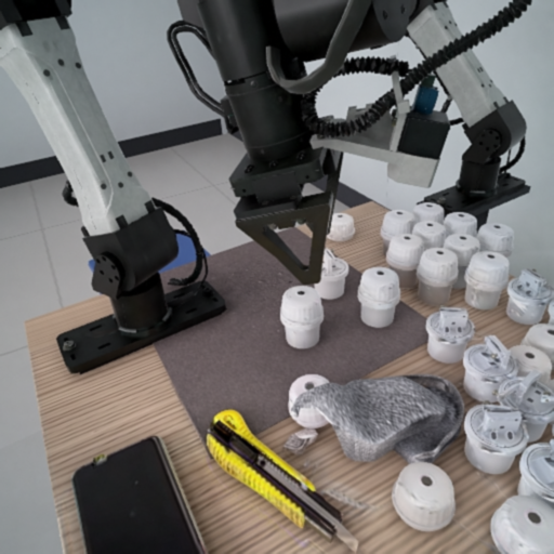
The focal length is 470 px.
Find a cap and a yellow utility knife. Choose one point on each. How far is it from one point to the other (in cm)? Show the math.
Cap: at (431, 516), depth ≈ 35.7 cm
Yellow utility knife: at (232, 443), depth ≈ 41.9 cm
Difference in the image plane ≈ 16.0 cm
Depth difference = 41.9 − 35.7 = 6.2 cm
Straight-line distance = √(difference in the image plane² + depth difference²) = √(16.0² + 6.2²) = 17.2 cm
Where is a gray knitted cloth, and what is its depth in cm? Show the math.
Pixel: (399, 410)
Edge pixels: (376, 378), (380, 457)
Span in the image = √((380 − 376)² + (457 − 378)²) = 79 px
Actual span ≈ 7.0 cm
Depth = focal length × actual span ÷ span in the image = 470 × 7.0 ÷ 79 = 41.6 cm
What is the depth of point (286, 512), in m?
0.377
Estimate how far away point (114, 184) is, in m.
0.468
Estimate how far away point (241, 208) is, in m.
0.328
